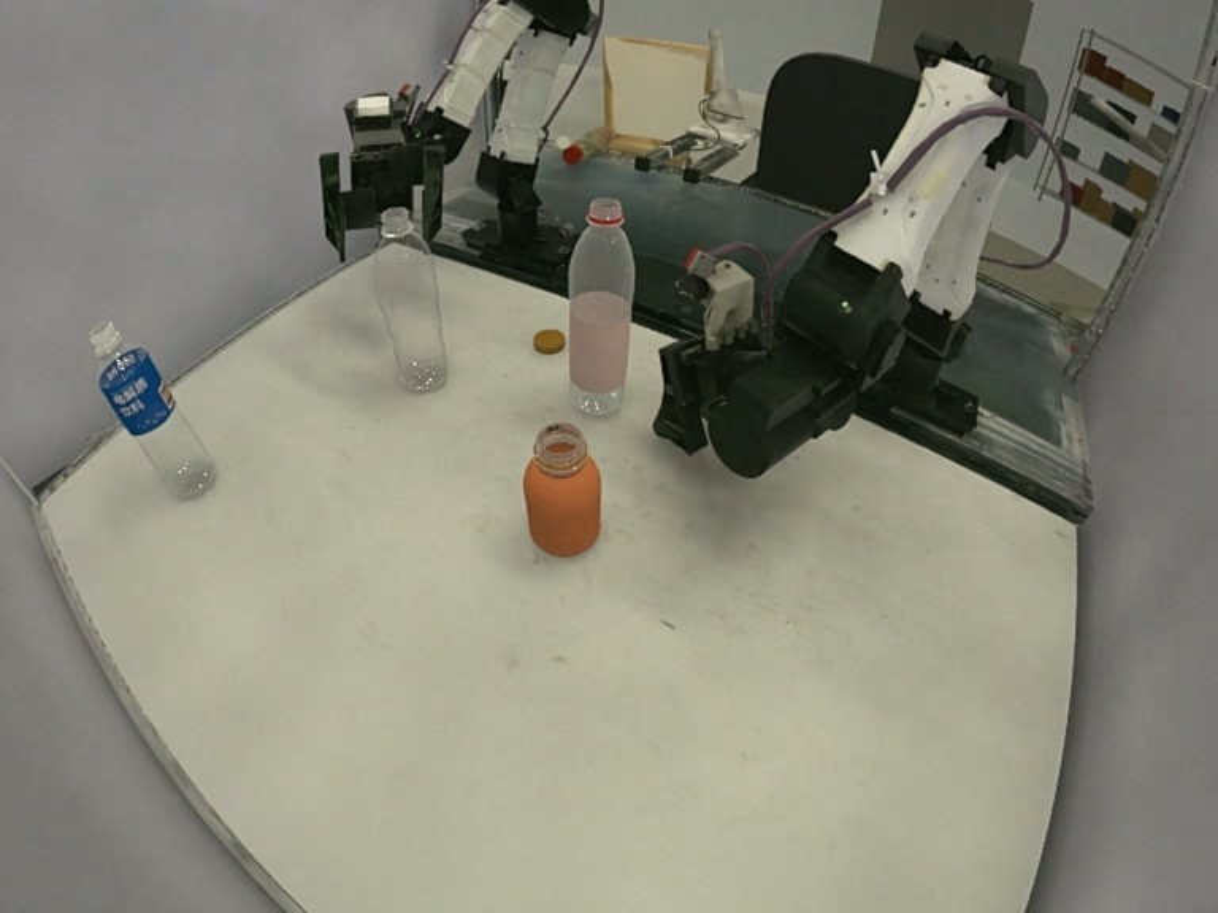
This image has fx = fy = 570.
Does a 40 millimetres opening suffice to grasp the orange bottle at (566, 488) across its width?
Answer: No
